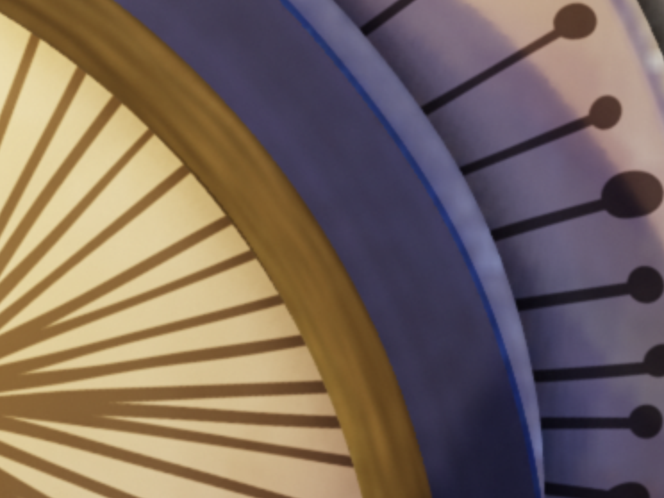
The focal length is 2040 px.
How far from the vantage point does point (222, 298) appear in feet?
0.413

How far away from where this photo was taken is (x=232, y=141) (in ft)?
0.327

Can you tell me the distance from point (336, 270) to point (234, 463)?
0.100ft

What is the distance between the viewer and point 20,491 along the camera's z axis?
129 mm

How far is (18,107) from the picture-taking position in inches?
4.95

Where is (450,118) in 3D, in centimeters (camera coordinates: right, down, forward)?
(0.7, -0.8, 12.3)

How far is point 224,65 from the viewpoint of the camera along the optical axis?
3.92 inches

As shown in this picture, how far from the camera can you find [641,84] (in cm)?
12.2

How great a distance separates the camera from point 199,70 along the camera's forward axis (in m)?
0.100

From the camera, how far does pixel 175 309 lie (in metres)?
0.126

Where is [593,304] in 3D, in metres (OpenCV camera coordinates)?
(0.016, 0.003, 0.124)

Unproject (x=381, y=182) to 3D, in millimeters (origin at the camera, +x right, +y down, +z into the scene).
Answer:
(2, -3, 100)

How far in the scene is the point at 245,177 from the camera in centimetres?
10.0
